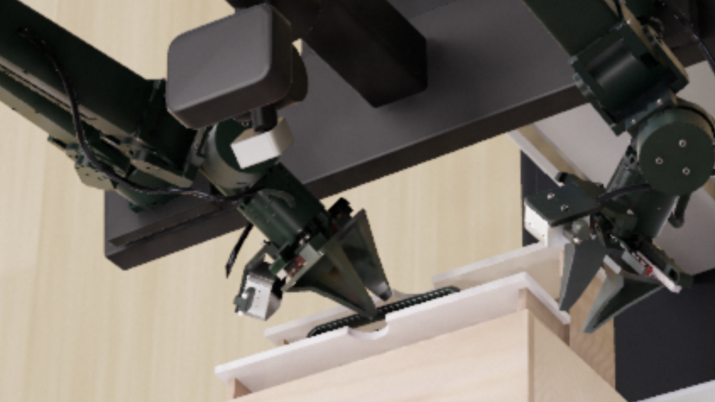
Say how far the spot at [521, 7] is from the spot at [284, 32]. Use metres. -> 0.35
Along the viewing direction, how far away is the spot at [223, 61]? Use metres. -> 3.54
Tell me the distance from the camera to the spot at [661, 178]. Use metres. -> 3.39
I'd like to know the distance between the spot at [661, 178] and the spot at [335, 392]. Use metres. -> 0.44
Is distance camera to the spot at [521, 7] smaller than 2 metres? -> no
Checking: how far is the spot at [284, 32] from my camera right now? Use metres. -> 3.55
